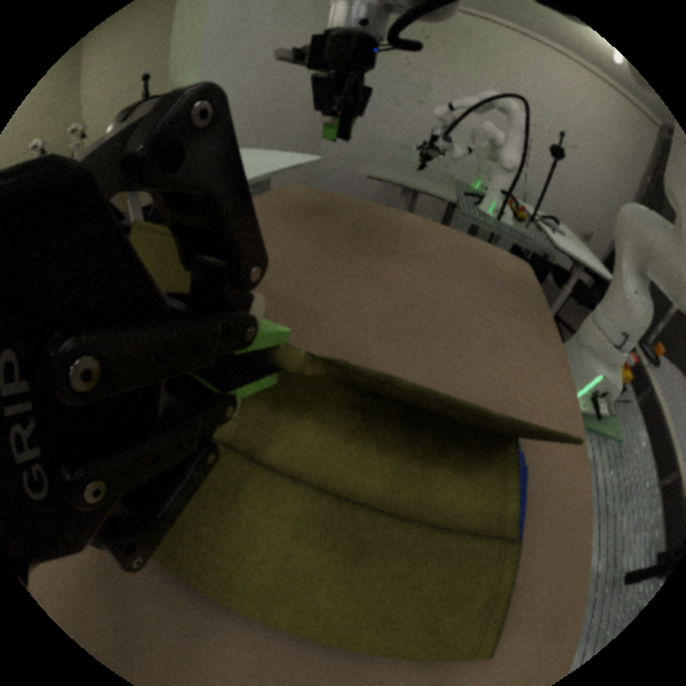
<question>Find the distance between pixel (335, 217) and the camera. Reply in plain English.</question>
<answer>The depth is 17.9 in.</answer>
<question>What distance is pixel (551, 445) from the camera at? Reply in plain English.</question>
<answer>7.9 in or so.</answer>
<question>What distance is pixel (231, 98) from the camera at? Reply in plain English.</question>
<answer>About 44.3 in.</answer>
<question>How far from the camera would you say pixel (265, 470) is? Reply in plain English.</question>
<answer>It's about 5.5 in away.</answer>
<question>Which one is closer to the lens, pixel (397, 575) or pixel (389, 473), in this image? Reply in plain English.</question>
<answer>pixel (397, 575)</answer>
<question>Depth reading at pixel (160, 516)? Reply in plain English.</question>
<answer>About 2.4 in.</answer>
